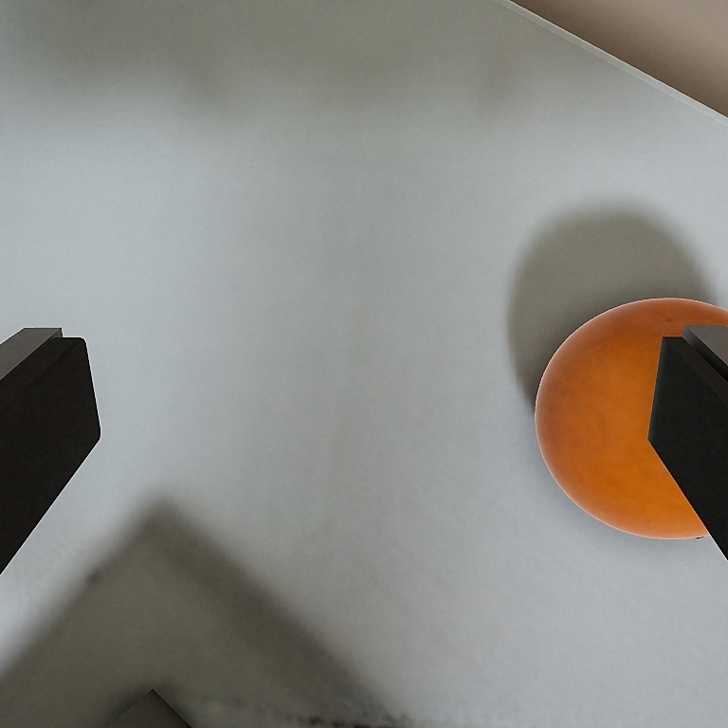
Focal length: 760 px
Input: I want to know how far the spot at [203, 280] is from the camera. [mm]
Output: About 174mm
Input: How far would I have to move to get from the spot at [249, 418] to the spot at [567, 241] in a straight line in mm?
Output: About 82mm
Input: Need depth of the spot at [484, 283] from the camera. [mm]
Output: About 172mm
